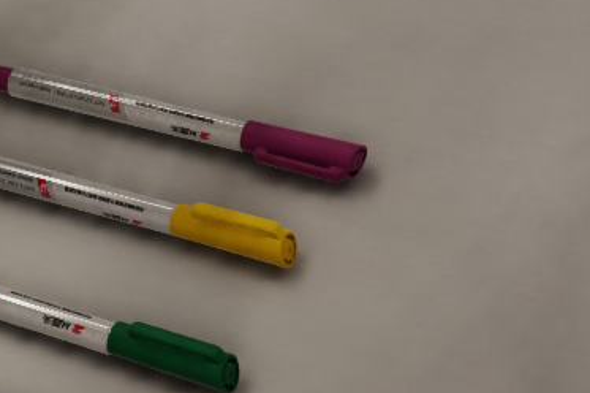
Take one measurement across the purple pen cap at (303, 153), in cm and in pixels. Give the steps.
Physical span ≈ 4.2 cm
Opposite edges: (240, 139), (361, 166)
Span in pixels = √((361 - 240)² + (166 - 139)²) = 124 px
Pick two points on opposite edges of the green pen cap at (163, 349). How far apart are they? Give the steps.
Physical span ≈ 4.3 cm
Opposite edges: (109, 331), (238, 374)
Span in pixels = √((238 - 109)² + (374 - 331)²) = 136 px
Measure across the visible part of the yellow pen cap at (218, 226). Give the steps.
Physical span ≈ 4.2 cm
Opposite edges: (172, 213), (297, 249)
Span in pixels = √((297 - 172)² + (249 - 213)²) = 130 px
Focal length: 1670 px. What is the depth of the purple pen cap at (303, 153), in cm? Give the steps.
Distance from the camera = focal length · physical span / span in pixels = 1670 · 4.2 / 124 = 56.6 cm
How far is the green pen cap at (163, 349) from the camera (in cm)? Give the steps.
Distance from the camera = focal length · physical span / span in pixels = 1670 · 4.3 / 136 = 52.8 cm
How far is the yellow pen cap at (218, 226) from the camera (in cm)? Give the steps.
Distance from the camera = focal length · physical span / span in pixels = 1670 · 4.2 / 130 = 54.0 cm
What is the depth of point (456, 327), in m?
0.514
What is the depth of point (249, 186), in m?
0.566
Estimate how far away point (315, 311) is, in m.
0.527
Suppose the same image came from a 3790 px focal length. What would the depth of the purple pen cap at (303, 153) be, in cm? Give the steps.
Distance from the camera = focal length · physical span / span in pixels = 3790 · 4.2 / 124 = 128.4 cm
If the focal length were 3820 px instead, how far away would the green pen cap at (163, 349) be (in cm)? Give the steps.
Distance from the camera = focal length · physical span / span in pixels = 3820 · 4.3 / 136 = 120.8 cm
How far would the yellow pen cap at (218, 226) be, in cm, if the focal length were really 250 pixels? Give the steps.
Distance from the camera = focal length · physical span / span in pixels = 250 · 4.2 / 130 = 8.1 cm
